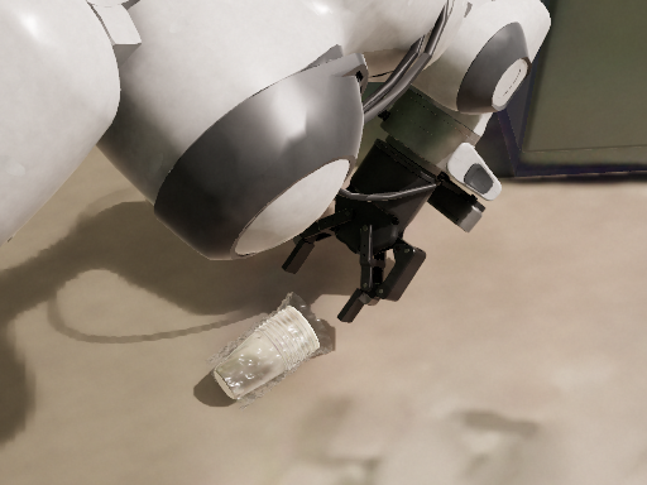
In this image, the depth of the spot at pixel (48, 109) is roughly 0.319 metres.
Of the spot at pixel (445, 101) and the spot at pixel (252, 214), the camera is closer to the spot at pixel (252, 214).
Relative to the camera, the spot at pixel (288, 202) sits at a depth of 0.384 metres.
